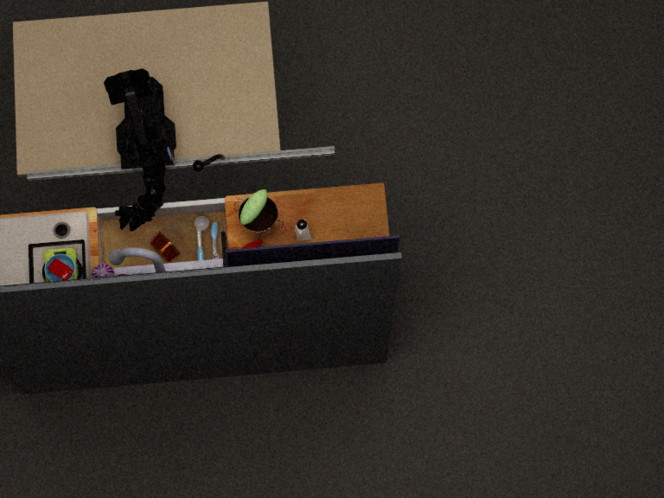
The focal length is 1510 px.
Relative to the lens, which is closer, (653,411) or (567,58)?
(653,411)

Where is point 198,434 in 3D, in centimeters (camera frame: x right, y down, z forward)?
(-39.5, 54.9, 447.8)

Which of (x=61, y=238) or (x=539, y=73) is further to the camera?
(x=539, y=73)

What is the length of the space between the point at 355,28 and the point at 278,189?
0.598m

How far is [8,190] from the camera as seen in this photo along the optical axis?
15.435ft

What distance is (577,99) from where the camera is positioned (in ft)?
15.720

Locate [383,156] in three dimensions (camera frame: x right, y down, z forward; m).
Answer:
(0.161, -0.288, 4.736)

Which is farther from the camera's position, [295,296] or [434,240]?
[434,240]

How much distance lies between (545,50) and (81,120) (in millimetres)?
1619

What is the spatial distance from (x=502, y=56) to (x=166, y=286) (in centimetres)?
173.3

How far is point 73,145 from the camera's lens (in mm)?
3969

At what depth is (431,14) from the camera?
488.0 cm

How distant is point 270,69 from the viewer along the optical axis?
4.032 metres

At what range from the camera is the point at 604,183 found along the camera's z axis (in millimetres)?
4708

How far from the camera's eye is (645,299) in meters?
4.597

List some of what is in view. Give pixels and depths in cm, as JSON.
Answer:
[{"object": "orange container", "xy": [163, 246], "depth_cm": 387.7}, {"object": "green bumpy bitter melon", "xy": [253, 203], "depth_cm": 379.5}]

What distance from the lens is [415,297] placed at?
4600 mm

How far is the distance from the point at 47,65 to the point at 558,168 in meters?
1.636
